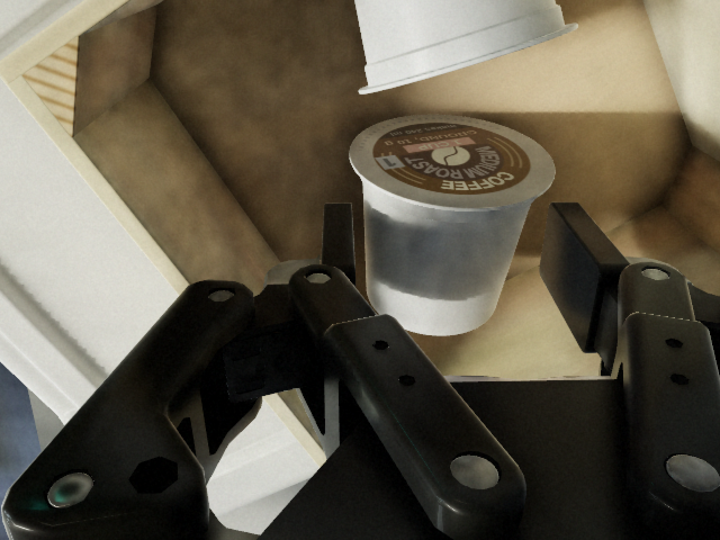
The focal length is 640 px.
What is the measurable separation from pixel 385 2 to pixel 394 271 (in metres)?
0.063

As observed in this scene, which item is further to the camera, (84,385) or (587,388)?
(84,385)

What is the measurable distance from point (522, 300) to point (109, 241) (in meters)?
0.129

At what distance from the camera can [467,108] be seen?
0.181 metres

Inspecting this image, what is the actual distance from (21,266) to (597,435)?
181 millimetres

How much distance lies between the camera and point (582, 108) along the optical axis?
182 mm

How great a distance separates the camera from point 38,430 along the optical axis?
0.384m

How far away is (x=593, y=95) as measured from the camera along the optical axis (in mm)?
181

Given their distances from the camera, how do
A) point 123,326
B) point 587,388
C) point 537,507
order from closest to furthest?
point 537,507, point 587,388, point 123,326

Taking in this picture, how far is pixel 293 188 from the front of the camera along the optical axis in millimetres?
190

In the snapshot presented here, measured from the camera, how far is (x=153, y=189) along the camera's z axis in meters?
0.144

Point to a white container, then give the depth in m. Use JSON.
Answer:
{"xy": [458, 195], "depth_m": 0.144}

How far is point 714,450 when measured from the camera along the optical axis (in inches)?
3.10

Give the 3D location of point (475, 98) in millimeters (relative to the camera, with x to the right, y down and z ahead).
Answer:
(32, -48, 180)

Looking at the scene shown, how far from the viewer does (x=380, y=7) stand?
133 mm

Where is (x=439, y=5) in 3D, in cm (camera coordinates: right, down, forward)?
(1.6, -5.2, 12.7)

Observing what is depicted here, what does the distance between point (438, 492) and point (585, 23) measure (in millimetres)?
143

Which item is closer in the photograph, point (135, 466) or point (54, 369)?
point (135, 466)
